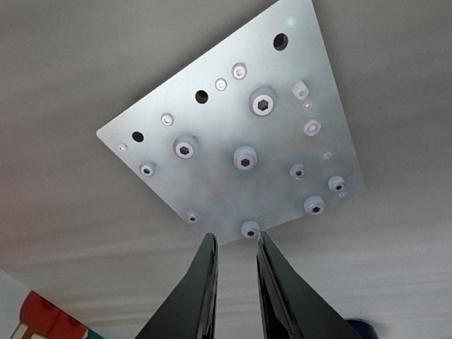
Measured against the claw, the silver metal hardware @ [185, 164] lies left.
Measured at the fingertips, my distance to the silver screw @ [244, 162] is 4.3 cm.
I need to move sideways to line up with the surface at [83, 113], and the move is 10.1 cm to the left.
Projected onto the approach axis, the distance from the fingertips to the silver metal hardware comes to 3.6 cm.
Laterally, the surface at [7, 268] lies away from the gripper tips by 27.3 cm to the left.
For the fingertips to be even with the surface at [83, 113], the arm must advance 7.7 cm.
